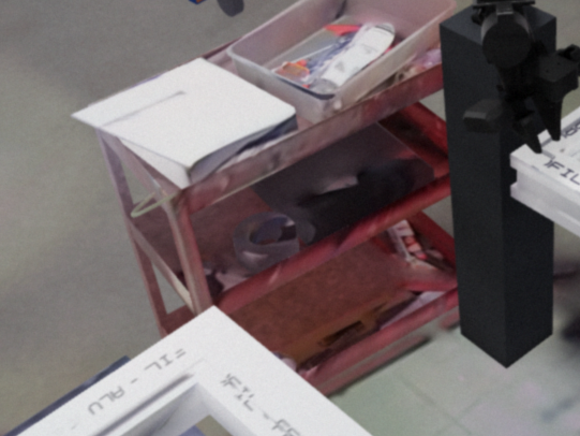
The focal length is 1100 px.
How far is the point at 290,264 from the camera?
2080 mm

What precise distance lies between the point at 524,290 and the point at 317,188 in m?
0.47

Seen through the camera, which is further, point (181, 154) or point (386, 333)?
point (386, 333)

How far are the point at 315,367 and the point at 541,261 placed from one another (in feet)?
1.68

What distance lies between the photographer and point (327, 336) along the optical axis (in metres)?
2.38

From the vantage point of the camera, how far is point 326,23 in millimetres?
2217

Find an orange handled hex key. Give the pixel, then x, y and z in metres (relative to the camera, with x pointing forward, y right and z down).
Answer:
[303,71], at (2.078, 0.026, -0.276)

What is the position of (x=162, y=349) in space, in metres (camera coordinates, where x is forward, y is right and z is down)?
(1.346, -0.156, 0.161)

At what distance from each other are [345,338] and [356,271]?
219 millimetres

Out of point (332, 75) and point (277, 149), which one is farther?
point (332, 75)

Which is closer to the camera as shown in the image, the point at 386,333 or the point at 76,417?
the point at 76,417

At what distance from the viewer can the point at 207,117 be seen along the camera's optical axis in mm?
1926

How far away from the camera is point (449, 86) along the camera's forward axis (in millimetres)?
1988

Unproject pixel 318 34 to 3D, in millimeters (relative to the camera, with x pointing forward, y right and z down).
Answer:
(2196, 58, -364)

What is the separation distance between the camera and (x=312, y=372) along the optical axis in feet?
7.53

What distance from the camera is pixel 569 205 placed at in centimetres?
146.7

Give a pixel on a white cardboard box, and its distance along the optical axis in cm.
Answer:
(197, 95), 198.3 cm

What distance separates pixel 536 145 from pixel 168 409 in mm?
592

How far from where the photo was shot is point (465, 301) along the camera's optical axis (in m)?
2.35
